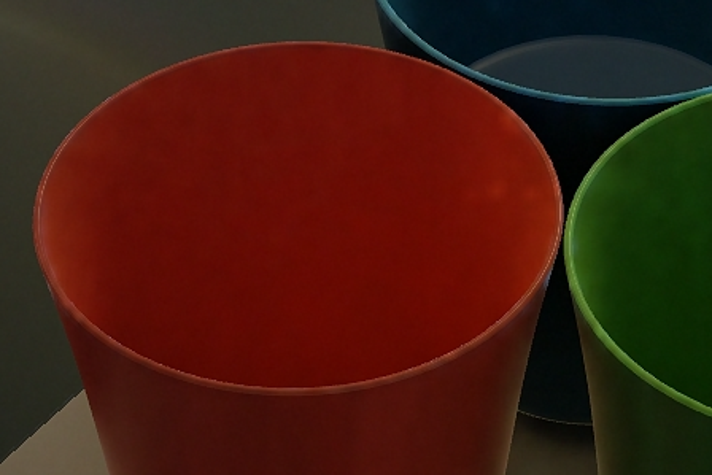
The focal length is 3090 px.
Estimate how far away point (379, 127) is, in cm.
48.8
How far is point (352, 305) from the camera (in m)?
0.510
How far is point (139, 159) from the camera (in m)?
0.480
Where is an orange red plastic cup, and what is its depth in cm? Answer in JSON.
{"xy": [288, 256], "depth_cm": 50.4}
